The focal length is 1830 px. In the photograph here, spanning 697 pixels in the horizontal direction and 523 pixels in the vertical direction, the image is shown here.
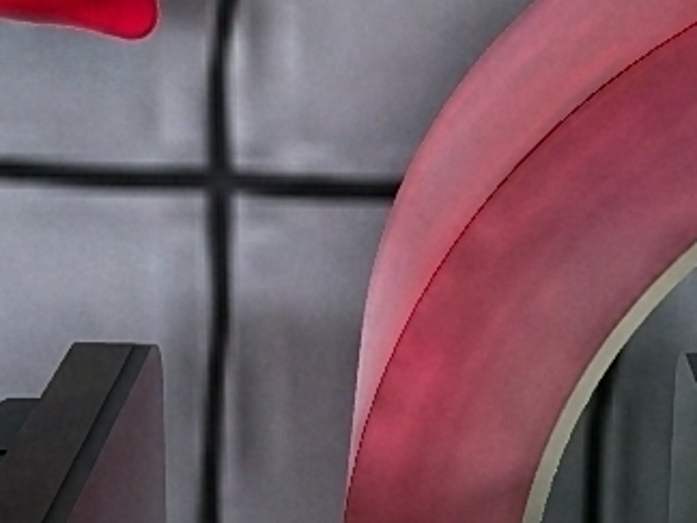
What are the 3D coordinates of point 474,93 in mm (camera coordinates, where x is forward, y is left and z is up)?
(157, -11, 14)

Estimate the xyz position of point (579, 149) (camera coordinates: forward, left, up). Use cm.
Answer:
(12.3, -1.6, 0.8)

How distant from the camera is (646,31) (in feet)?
0.42

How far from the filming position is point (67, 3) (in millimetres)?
148

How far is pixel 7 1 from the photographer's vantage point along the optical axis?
147 millimetres

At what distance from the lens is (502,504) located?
13.2cm

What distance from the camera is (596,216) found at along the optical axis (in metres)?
0.12

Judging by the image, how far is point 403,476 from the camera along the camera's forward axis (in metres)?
0.13

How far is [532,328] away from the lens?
0.13 metres

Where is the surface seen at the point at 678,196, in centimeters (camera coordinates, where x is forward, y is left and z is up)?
(12.4, -2.3, 0.4)

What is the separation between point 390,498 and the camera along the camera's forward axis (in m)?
0.13

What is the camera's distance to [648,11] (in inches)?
5.18
